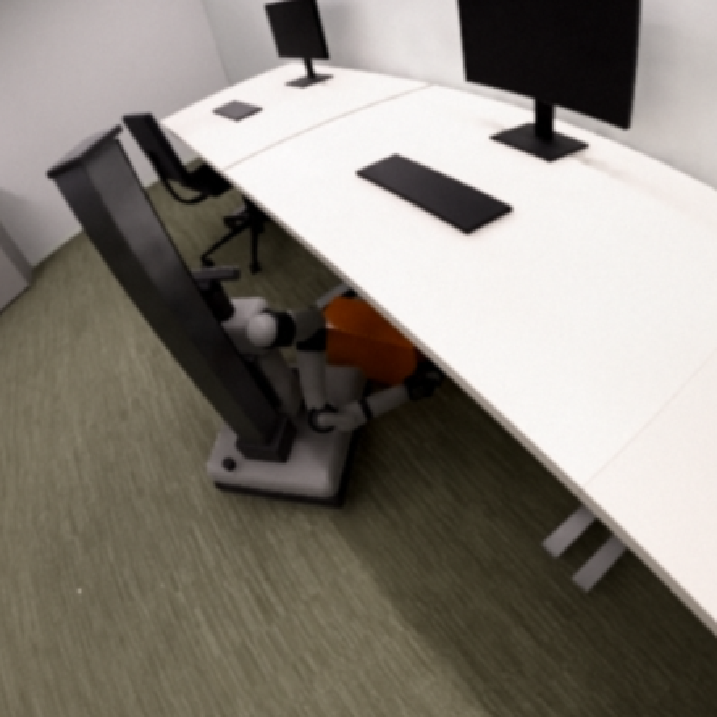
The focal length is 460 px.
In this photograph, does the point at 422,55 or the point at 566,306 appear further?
the point at 422,55

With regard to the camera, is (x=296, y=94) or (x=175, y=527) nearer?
(x=175, y=527)

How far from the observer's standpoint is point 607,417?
1.783ft

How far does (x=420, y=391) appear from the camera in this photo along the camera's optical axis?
1.323 m

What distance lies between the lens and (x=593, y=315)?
66.1 centimetres

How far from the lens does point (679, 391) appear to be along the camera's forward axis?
21.18 inches

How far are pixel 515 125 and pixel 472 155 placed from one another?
0.257 metres

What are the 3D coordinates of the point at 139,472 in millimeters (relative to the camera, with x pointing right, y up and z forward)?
(-933, -448, 1748)

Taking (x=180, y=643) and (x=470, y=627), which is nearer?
(x=470, y=627)

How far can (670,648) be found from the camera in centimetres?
87.7

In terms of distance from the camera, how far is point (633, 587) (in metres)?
1.031

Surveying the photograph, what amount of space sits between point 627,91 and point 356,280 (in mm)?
714

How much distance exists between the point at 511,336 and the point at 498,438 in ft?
2.895

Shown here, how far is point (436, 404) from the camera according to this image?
5.295ft

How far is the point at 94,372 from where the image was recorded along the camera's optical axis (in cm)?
227.6

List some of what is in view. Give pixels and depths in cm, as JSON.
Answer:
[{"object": "monitor", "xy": [553, 34], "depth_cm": 81.5}, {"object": "keyboard", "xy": [423, 181], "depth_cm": 100.5}]

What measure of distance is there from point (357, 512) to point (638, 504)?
106.9 cm

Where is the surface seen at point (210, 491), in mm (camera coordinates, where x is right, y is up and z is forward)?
(-560, -479, 1604)
